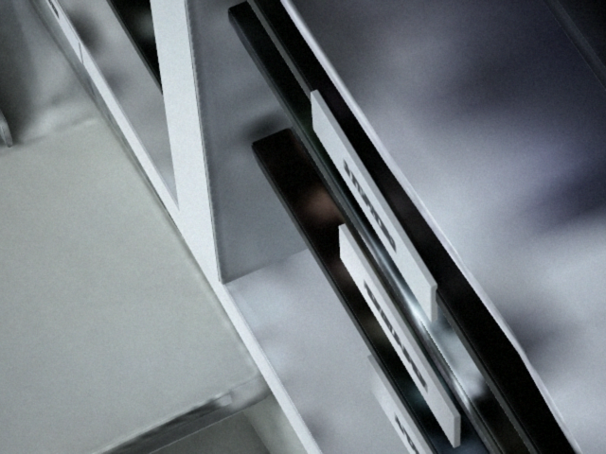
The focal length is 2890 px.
the point at (19,134) distance from lens (cm): 129.2
estimated depth of the point at (118,116) (cm): 95.2
farther item, the point at (467,49) vs the point at (175,202): point at (175,202)
distance camera to the point at (264,438) (cm): 126.3
distance the point at (19,134) to the point at (118,116) (cm): 34.7
direct distance the point at (264,438)–the point at (175,202) (cm): 35.7
depth of the point at (202,3) (cm): 78.8
camera depth of the point at (257,1) (cm): 71.1
